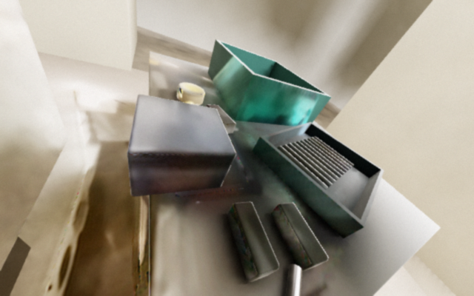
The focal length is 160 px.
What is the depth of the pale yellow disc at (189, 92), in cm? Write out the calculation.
Real size ≈ 6.5 cm
Edges: (177, 90), (204, 96)
Size in the image = sqrt((204 - 177)^2 + (96 - 90)^2) = 28 px
Distance from the camera = focal length * real size / size in the image = 160 * 6.5 / 28 = 37.1 cm
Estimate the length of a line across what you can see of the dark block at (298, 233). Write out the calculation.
Real size ≈ 3.7 cm
Edges: (284, 241), (310, 228)
Size in the image = sqrt((310 - 284)^2 + (241 - 228)^2) = 29 px
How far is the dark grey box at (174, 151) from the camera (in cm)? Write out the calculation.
Real size ≈ 11.2 cm
Edges: (129, 143), (232, 162)
Size in the image = sqrt((232 - 129)^2 + (162 - 143)^2) = 105 px
Distance from the camera = focal length * real size / size in the image = 160 * 11.2 / 105 = 17.1 cm
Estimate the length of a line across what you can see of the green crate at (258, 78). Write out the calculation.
Real size ≈ 42.7 cm
Edges: (207, 73), (318, 113)
Size in the image = sqrt((318 - 207)^2 + (113 - 73)^2) = 118 px
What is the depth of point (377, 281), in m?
0.212
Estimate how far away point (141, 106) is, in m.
0.201
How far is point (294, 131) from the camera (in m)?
0.421
